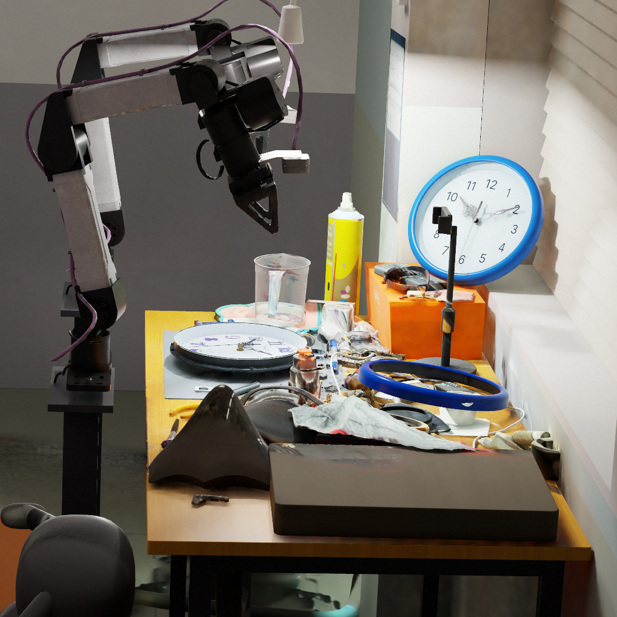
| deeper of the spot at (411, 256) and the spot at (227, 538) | The spot at (411, 256). |
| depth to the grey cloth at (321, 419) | 3.31 m. |
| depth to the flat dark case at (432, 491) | 3.06 m. |
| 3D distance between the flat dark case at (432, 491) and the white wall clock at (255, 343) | 0.77 m. |
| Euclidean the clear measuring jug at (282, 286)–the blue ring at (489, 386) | 0.48 m. |
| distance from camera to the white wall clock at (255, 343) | 3.76 m. |
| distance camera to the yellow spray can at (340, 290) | 4.04 m. |
